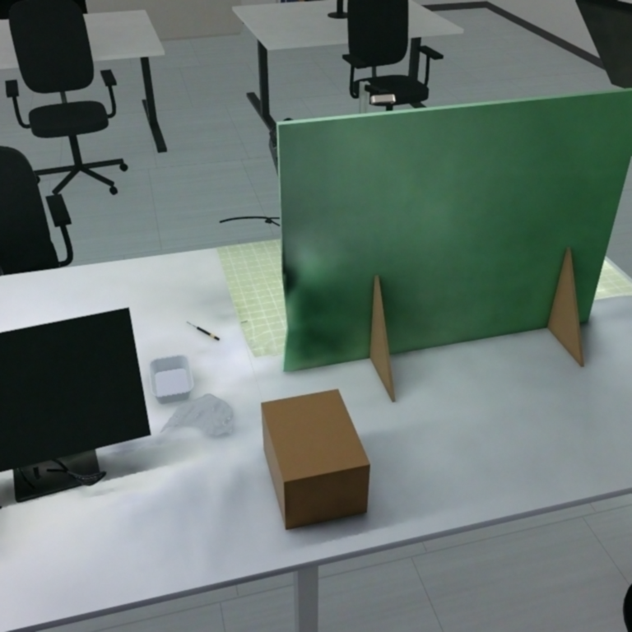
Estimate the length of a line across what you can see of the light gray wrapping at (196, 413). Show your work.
Actual span: about 16.4 cm
Endpoints: (174, 412), (233, 415)
Span in pixels = sqrt((233 - 174)^2 + (415 - 412)^2) = 59 px
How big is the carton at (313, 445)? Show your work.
Actual span: about 30.7 cm
Endpoints: (303, 395), (330, 520)
Span in pixels = sqrt((330 - 303)^2 + (520 - 395)^2) = 128 px
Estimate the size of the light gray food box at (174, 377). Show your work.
Actual span: about 12.0 cm
Endpoints: (149, 382), (192, 375)
Span in pixels = sqrt((192 - 149)^2 + (382 - 375)^2) = 44 px
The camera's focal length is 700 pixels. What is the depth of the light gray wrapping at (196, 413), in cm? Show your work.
Depth = focal length * actual span / span in pixels = 700 * 16.4 / 59 = 194.6 cm
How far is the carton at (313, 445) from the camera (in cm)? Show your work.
Depth = focal length * actual span / span in pixels = 700 * 30.7 / 128 = 167.9 cm
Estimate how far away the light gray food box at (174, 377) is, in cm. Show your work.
Depth = focal length * actual span / span in pixels = 700 * 12.0 / 44 = 190.9 cm
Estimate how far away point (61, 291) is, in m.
2.417
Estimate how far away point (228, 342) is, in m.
2.191
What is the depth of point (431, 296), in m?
2.049
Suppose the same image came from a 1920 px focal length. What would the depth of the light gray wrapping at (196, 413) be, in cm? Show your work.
Depth = focal length * actual span / span in pixels = 1920 * 16.4 / 59 = 533.7 cm
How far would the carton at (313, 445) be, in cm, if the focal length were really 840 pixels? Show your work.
Depth = focal length * actual span / span in pixels = 840 * 30.7 / 128 = 201.5 cm
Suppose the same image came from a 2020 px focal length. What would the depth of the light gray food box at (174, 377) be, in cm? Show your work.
Depth = focal length * actual span / span in pixels = 2020 * 12.0 / 44 = 550.9 cm
